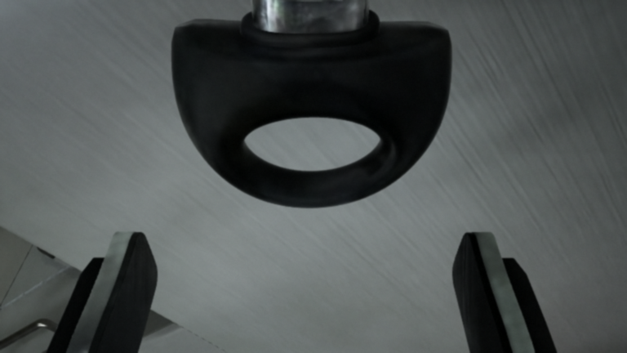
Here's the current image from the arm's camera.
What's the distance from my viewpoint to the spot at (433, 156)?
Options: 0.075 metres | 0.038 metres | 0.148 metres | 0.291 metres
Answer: 0.291 metres
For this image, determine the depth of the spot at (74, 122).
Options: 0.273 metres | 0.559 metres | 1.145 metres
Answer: 0.273 metres
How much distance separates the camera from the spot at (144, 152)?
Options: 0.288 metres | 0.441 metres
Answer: 0.288 metres
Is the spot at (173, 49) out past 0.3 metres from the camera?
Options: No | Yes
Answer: No
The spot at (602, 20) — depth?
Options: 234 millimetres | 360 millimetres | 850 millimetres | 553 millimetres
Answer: 234 millimetres
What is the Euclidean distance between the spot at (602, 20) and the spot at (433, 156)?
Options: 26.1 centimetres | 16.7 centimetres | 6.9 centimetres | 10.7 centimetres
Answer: 10.7 centimetres
